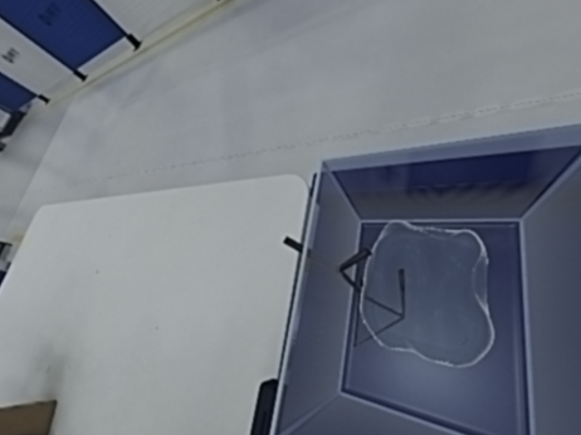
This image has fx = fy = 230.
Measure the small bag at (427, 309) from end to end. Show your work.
True span ≈ 4.8 cm
Endpoints: (421, 356), (439, 229)
Span in the image = √((439 − 421)² + (356 − 229)²) = 128 px
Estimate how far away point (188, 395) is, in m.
0.311
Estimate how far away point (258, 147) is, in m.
1.473
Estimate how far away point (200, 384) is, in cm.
30.8
